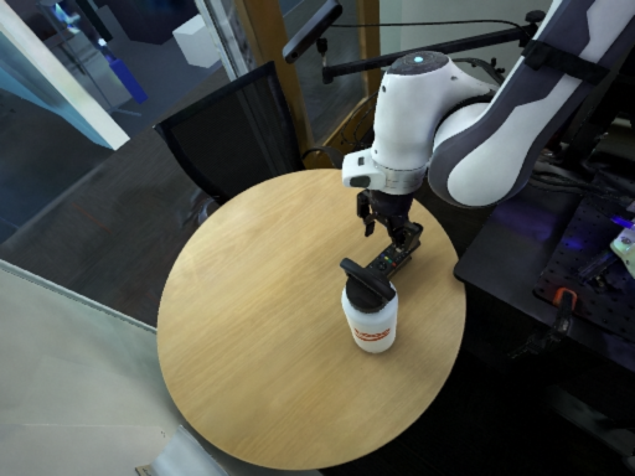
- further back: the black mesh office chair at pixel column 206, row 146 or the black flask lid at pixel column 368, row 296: black mesh office chair
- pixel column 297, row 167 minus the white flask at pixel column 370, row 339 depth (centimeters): 73.1
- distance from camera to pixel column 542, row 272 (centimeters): 60.5
